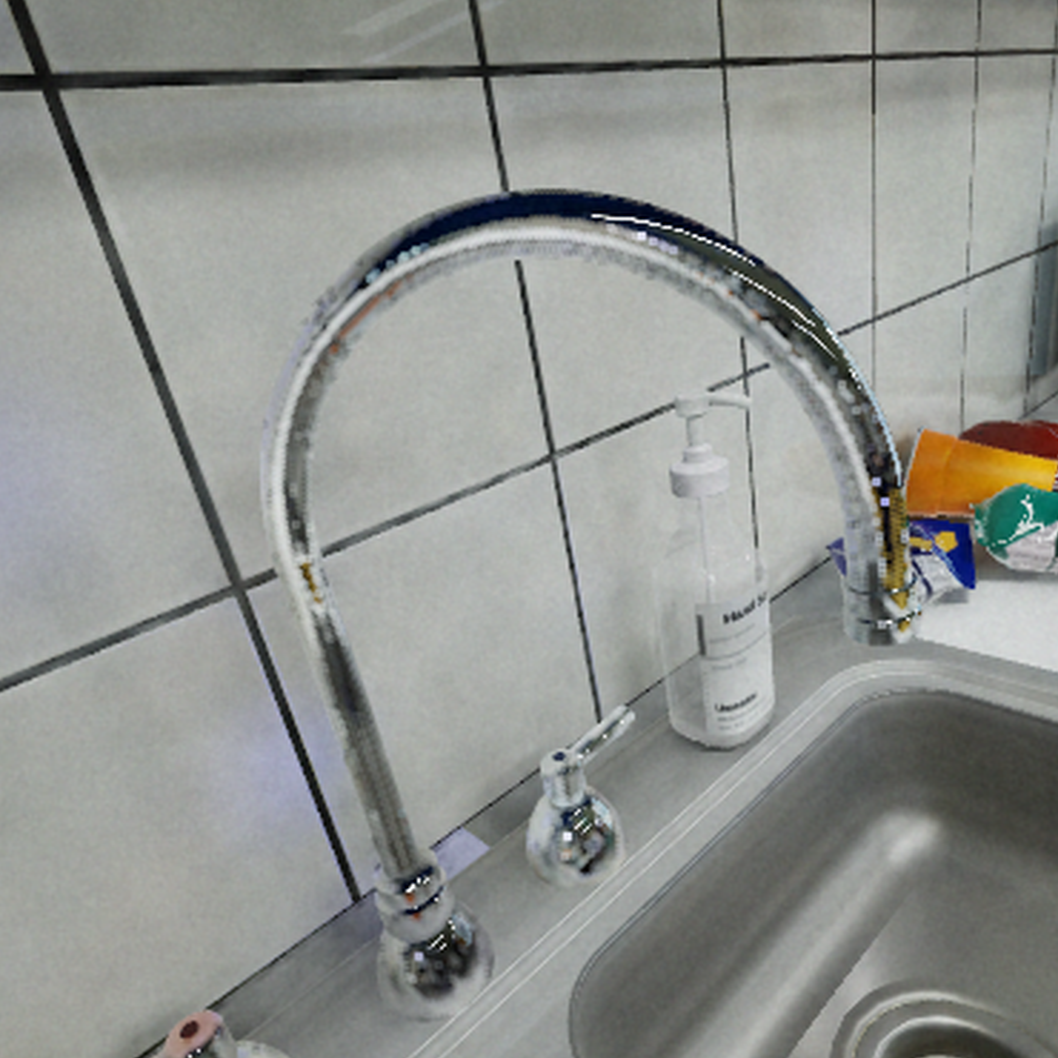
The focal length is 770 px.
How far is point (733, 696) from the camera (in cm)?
47.8
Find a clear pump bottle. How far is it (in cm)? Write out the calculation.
Position in the image: (733, 681)
Opposite edges: (693, 389), (723, 746)
Apparent size = sqrt((723 - 693)**2 + (746 - 389)**2) = 358 px
Actual size ~ 22.4 cm
Distance = focal length * actual size / apparent size = 770 * 22.4 / 358 = 48.2 cm
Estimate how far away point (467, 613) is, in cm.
44.9
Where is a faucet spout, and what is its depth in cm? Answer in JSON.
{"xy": [484, 227], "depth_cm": 21.0}
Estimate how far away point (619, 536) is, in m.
0.523
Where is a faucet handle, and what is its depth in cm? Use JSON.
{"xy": [567, 782], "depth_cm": 40.6}
